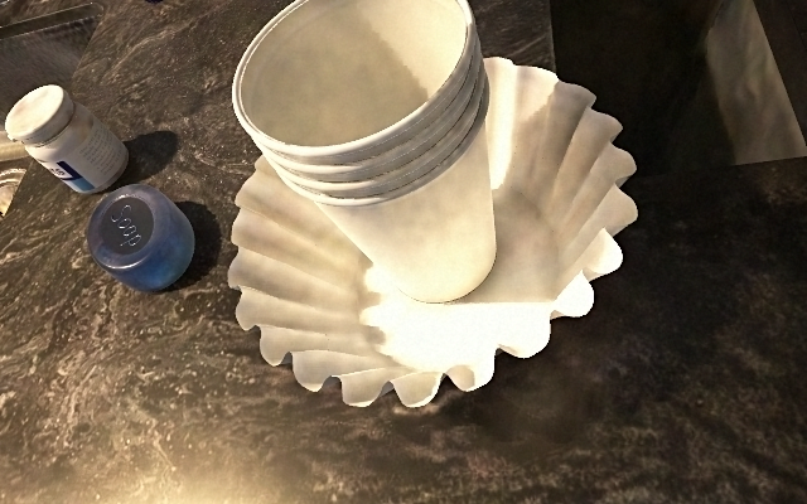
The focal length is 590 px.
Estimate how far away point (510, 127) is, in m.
0.301
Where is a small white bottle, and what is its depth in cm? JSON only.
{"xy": [87, 154], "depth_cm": 40.1}
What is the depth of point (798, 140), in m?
0.392
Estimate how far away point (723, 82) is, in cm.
51.2
